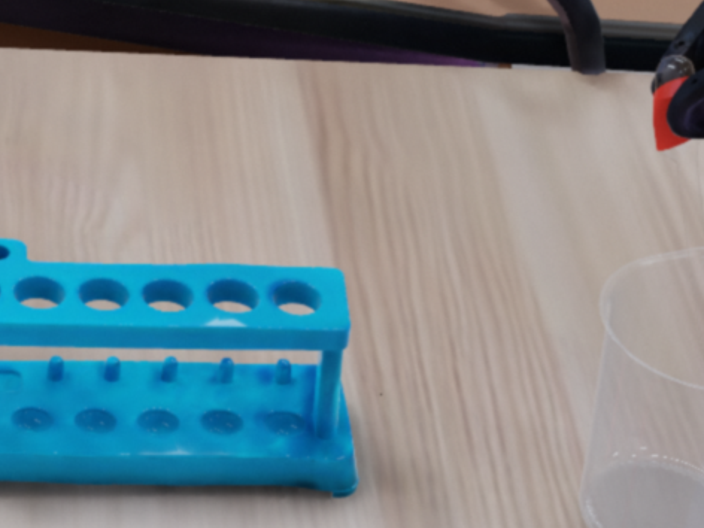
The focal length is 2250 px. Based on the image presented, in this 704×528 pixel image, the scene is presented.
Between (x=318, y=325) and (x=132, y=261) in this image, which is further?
(x=132, y=261)

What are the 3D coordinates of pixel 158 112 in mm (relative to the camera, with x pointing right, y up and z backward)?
(-86, 67, -1001)

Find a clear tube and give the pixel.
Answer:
(664, 87)

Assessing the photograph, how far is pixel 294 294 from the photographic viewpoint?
2.603ft

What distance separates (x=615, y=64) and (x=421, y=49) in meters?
0.093

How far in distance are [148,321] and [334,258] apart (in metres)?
0.179

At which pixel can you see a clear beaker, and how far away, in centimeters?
[703, 442], 76.1 centimeters

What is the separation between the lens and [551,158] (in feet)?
3.316

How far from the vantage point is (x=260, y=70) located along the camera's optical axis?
103.9 centimetres

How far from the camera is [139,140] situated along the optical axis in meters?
0.981

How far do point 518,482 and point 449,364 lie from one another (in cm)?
6.9

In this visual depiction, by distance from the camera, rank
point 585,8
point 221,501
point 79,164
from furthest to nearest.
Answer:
point 585,8 > point 79,164 > point 221,501

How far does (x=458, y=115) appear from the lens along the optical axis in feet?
3.378

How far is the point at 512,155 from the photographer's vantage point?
1009 mm

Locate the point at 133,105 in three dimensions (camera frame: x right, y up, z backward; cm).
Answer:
(-9.8, 7.1, -100.3)

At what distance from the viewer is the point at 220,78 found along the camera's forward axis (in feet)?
3.379

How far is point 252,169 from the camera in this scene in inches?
38.37

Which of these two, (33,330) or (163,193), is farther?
(163,193)

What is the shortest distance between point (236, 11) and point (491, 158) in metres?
0.152

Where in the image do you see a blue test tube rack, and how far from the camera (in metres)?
[117,401], 0.816 metres
